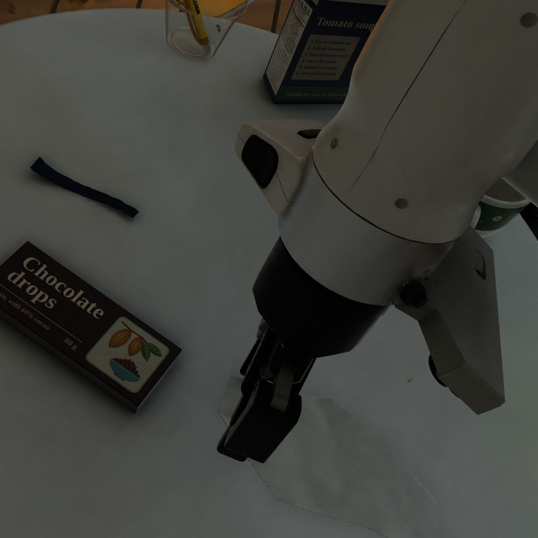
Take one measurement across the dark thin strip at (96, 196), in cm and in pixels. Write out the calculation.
True span ~ 9.8 cm
Edges: (34, 163), (133, 216)
Apparent span = sqrt((133 - 34)**2 + (216 - 163)**2) = 112 px
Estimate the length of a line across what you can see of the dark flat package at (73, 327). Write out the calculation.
True span ~ 6.4 cm
Edges: (53, 356), (99, 291)
Apparent span = sqrt((99 - 53)**2 + (356 - 291)**2) = 80 px
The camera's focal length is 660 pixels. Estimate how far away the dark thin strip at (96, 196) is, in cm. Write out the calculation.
Depth = focal length * true span / apparent span = 660 * 9.8 / 112 = 57.8 cm
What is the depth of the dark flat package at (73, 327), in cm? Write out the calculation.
Depth = focal length * true span / apparent span = 660 * 6.4 / 80 = 52.8 cm
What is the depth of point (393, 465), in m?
0.507
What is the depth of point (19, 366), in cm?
51.3
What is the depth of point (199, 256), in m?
0.611
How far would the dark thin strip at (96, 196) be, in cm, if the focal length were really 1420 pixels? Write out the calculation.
Depth = focal length * true span / apparent span = 1420 * 9.8 / 112 = 124.3 cm
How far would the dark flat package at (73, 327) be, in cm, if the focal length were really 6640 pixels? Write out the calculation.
Depth = focal length * true span / apparent span = 6640 * 6.4 / 80 = 531.2 cm
